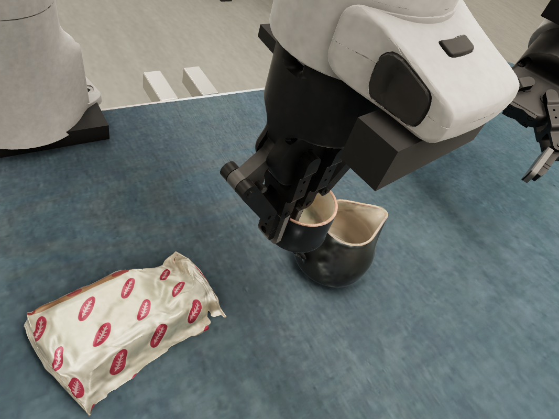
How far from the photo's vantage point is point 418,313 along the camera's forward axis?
48.9 cm

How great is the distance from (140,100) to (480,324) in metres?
1.587

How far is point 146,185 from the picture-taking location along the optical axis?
514 mm

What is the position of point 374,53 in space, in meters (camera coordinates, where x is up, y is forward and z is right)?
(0.068, 0.192, 0.041)

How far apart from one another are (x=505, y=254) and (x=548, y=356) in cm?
14.0

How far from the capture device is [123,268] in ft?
1.436

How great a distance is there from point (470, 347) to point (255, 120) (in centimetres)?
40.4

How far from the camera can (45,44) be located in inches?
17.29

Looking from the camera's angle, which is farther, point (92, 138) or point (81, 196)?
point (92, 138)

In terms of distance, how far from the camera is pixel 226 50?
84.71 inches

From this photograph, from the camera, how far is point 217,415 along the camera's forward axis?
14.61 inches

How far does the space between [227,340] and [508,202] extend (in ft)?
1.576

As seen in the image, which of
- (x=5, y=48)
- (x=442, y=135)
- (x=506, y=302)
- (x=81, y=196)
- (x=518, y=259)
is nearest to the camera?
(x=442, y=135)

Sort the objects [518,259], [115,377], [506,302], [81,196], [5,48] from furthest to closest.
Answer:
[518,259], [506,302], [81,196], [5,48], [115,377]

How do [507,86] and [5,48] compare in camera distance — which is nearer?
[507,86]

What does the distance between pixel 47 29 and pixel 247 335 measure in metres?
0.360

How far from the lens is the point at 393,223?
1.874 ft

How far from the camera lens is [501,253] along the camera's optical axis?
0.583 meters

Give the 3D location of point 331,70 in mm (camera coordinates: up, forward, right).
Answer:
(67, 211, 25)

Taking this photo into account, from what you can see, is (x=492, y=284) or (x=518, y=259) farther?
(x=518, y=259)

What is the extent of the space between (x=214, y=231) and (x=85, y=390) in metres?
0.205

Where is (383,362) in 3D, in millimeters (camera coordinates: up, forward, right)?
(-153, 440, 104)

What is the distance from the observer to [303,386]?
1.327 feet
